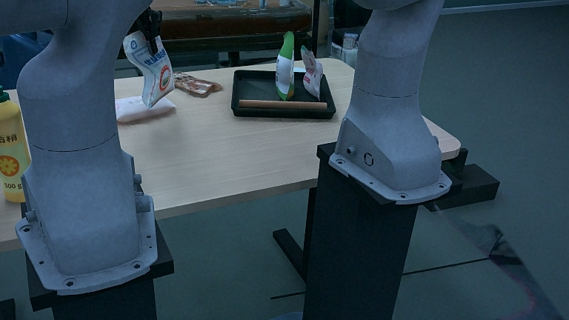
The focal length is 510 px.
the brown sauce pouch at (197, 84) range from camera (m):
1.51
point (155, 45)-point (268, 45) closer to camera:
point (155, 45)
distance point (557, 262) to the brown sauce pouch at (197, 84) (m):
1.58
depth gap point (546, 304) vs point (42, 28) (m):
1.29
